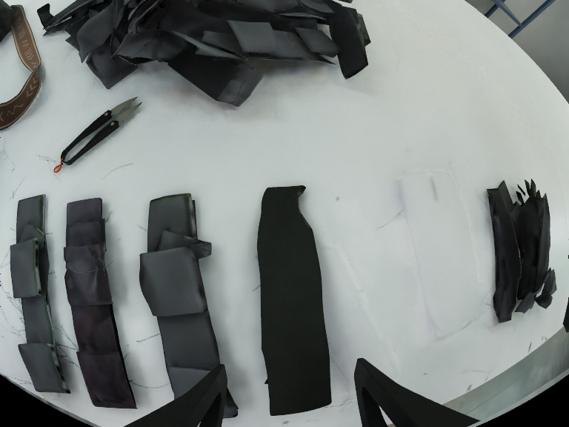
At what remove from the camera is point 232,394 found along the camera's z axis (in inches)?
7.40

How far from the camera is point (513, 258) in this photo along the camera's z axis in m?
0.276

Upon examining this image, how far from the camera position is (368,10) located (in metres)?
0.365

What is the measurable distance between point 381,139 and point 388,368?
0.261m

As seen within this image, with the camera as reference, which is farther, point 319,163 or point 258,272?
point 319,163

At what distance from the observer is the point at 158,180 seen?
21.8cm

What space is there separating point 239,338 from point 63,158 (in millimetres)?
256

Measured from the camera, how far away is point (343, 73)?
0.278 metres

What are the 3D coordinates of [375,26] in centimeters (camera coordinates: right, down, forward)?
(16.4, -33.4, 35.2)

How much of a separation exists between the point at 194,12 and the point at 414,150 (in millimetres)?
302

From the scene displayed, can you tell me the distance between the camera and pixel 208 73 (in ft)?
0.700

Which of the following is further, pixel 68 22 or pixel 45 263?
pixel 68 22

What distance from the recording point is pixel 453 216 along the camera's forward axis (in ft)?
0.935

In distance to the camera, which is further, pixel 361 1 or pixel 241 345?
pixel 361 1

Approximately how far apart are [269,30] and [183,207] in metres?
0.199

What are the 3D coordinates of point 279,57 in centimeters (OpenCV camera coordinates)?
(-0.5, -16.4, 23.5)

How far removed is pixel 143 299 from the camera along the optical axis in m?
0.192
